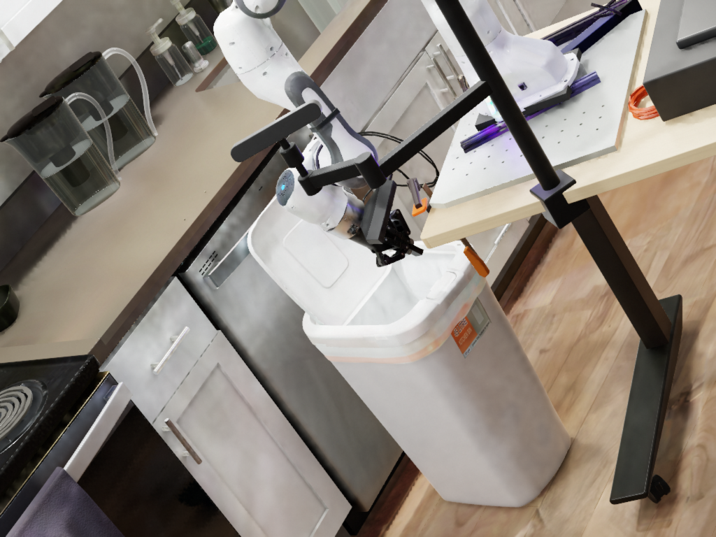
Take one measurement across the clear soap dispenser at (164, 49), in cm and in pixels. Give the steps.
True size ≈ 17.1 cm
Opposite edges: (151, 25), (184, 83)
Size in the image = √((184 − 151)² + (83 − 25)²) = 67 px
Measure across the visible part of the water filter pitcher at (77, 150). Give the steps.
True size ≈ 27.5 cm
Opposite edges: (34, 107), (117, 190)
Size in the image = √((117 − 34)² + (190 − 107)²) = 117 px
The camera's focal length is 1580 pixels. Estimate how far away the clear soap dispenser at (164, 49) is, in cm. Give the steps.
Distance from the camera = focal length × true size / size in the image = 1580 × 17.1 / 67 = 403.3 cm
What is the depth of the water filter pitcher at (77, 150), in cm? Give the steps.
Distance from the camera = focal length × true size / size in the image = 1580 × 27.5 / 117 = 371.4 cm
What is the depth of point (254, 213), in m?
3.555
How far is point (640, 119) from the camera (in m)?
2.883
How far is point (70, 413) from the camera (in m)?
3.105
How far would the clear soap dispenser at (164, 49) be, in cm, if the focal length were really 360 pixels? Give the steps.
Distance from the camera = focal length × true size / size in the image = 360 × 17.1 / 67 = 91.9 cm
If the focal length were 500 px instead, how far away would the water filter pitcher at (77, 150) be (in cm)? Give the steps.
Distance from the camera = focal length × true size / size in the image = 500 × 27.5 / 117 = 117.5 cm
